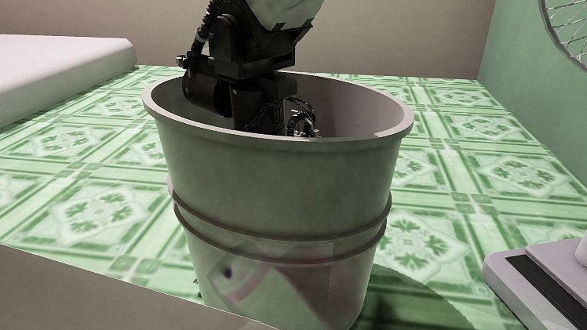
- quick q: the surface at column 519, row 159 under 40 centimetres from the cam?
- No.
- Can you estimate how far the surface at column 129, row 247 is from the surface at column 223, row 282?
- 30.5 centimetres.
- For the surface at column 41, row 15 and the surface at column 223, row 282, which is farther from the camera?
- The surface at column 41, row 15.
